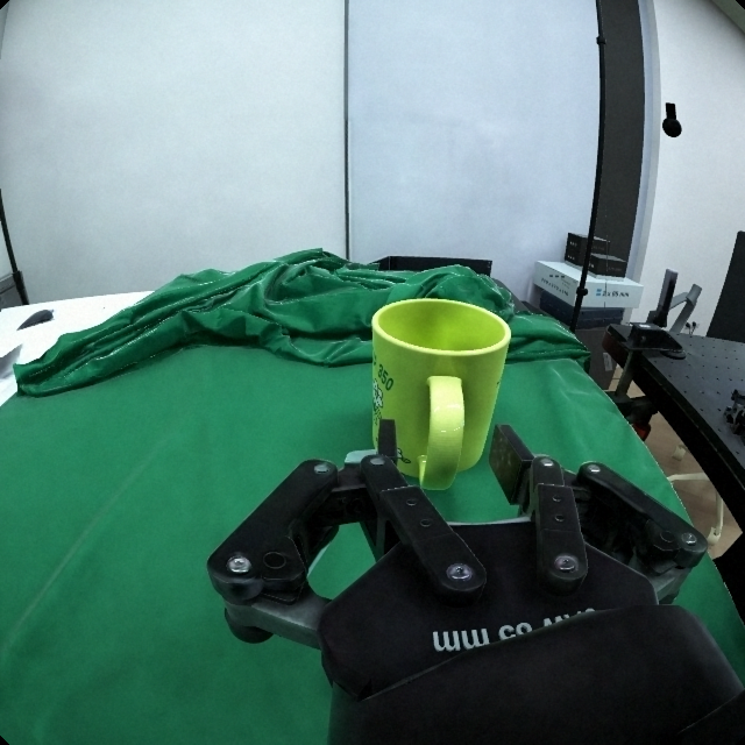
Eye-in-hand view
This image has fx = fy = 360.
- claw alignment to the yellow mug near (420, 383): 8 mm left / 17 mm up
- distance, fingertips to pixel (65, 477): 285 mm
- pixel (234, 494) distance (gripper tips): 136 mm
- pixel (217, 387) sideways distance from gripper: 179 mm left
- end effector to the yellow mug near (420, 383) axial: 31 mm
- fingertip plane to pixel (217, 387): 135 mm
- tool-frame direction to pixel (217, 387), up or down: down
